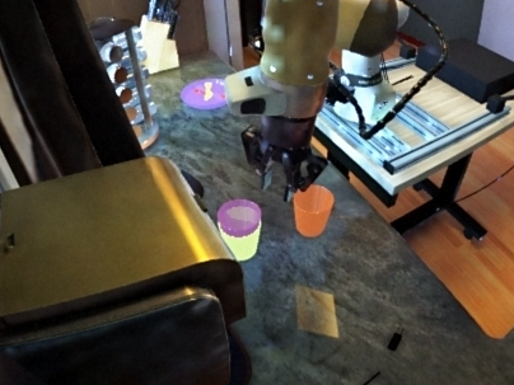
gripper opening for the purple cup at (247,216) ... 7.8cm
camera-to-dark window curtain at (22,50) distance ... 45.6cm
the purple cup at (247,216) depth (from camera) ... 67.7cm
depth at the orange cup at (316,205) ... 71.7cm
